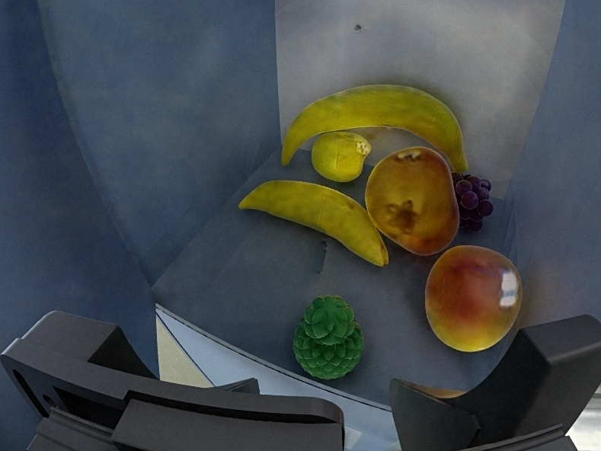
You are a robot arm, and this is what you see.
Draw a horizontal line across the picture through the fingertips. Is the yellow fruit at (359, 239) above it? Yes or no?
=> Yes.
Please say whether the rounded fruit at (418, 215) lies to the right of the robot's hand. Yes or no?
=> Yes.
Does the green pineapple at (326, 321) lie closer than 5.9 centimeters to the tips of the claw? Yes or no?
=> Yes.
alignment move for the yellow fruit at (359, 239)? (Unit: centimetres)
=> 2.5 centimeters to the right, then 2.5 centimeters up.
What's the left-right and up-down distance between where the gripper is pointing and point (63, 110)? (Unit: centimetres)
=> 12.6 centimeters to the left, then 13.2 centimeters up.
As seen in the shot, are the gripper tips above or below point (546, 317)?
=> Below.
